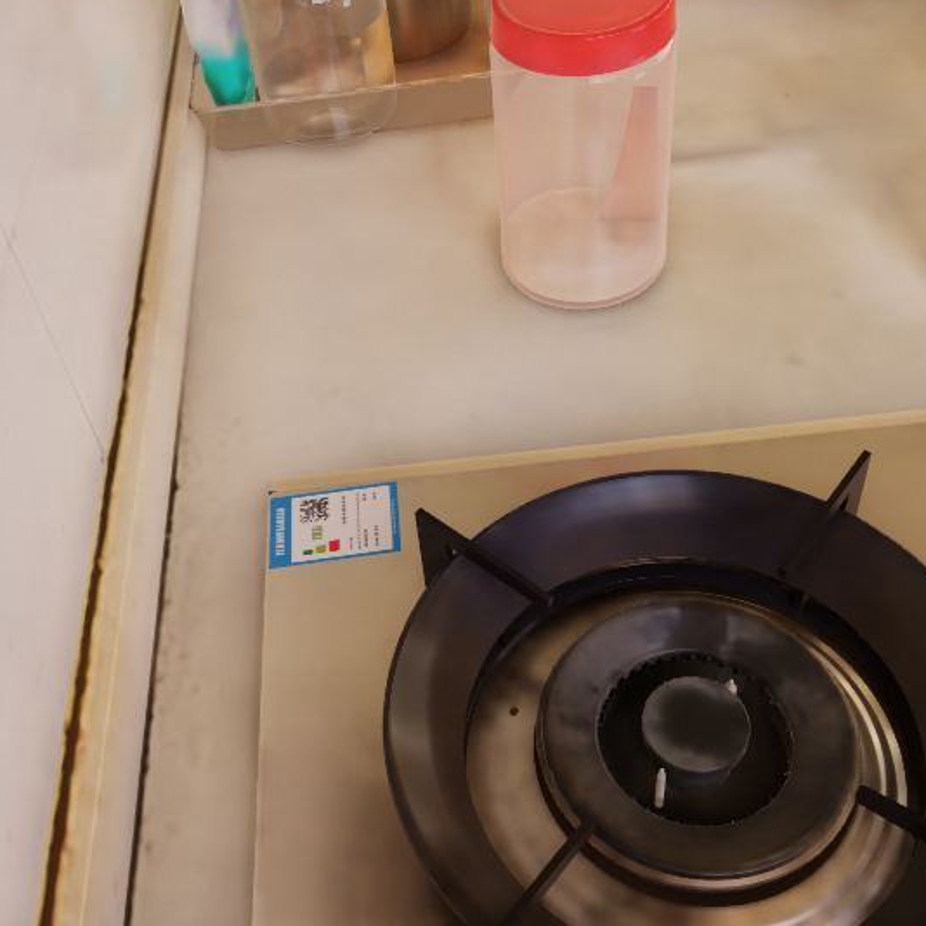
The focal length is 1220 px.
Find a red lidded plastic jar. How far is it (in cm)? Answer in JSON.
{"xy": [574, 240], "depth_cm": 69.0}
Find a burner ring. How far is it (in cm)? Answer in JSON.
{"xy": [736, 647], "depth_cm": 52.1}
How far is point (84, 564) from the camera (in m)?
0.570
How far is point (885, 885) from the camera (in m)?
0.472
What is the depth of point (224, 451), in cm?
68.7
